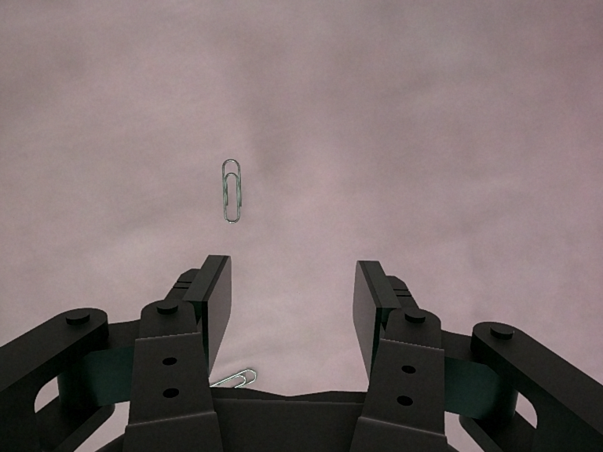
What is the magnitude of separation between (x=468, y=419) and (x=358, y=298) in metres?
0.049

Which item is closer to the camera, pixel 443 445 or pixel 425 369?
pixel 443 445

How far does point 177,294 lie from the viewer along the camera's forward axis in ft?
0.427

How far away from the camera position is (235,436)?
0.073 meters

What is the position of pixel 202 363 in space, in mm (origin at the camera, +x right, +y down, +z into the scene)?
(-17, 24, 81)

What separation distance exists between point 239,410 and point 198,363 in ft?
0.035

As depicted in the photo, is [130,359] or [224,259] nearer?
[130,359]

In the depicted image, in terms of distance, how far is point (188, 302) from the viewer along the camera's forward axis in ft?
0.376

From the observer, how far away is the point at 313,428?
0.076 metres

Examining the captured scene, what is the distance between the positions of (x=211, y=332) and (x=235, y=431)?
0.172ft

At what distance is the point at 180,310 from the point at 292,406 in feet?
0.137

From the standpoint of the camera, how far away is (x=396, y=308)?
11.6 cm

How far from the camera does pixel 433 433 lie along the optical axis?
0.064 m

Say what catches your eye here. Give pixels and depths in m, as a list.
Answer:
- silver paper clip (224,179): 0.202 m

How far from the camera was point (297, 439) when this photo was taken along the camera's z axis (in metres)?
0.073

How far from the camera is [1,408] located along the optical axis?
80 mm

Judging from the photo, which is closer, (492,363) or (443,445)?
(443,445)

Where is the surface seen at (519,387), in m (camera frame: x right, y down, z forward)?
(0.043, 0.032, 0.093)
